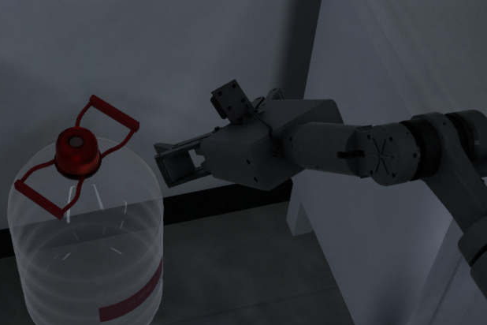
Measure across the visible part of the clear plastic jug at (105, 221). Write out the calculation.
Real size: about 26.4 cm
Edges: (11, 241), (163, 209)
Size in pixels = sqrt((163 - 11)^2 + (241 - 209)^2) = 155 px
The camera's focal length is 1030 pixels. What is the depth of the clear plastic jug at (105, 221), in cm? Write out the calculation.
Distance = focal length * real size / size in pixels = 1030 * 26.4 / 155 = 175.4 cm
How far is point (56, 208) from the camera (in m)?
1.61
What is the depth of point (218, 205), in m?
2.16
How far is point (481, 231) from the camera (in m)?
0.72
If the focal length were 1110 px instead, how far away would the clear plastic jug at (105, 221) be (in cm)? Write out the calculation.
Distance = focal length * real size / size in pixels = 1110 * 26.4 / 155 = 189.1 cm
